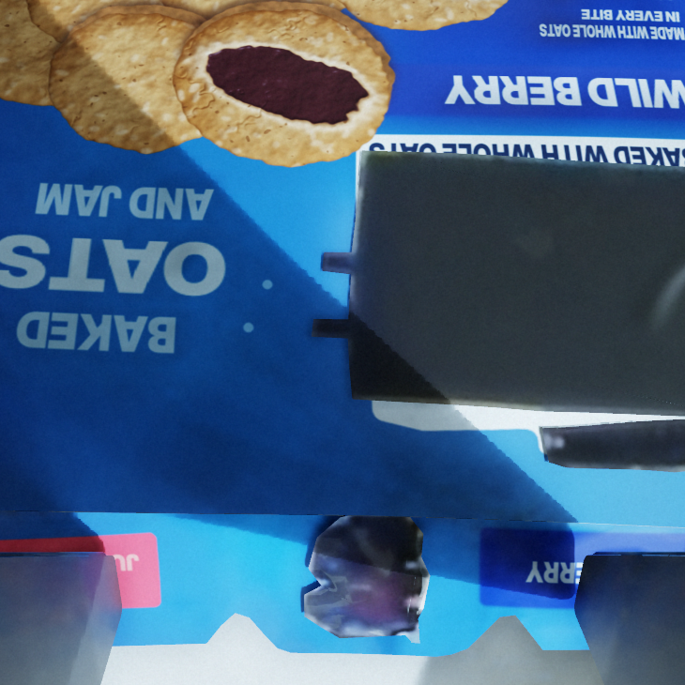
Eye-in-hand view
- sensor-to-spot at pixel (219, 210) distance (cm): 12.9
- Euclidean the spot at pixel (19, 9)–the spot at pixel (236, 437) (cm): 9.8
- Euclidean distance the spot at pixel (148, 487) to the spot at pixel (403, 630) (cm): 4.7
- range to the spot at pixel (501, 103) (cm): 14.0
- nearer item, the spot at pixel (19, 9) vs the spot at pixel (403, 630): spot at pixel (403, 630)
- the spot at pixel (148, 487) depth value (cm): 11.2
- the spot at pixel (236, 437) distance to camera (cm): 11.5
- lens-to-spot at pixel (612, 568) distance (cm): 10.4
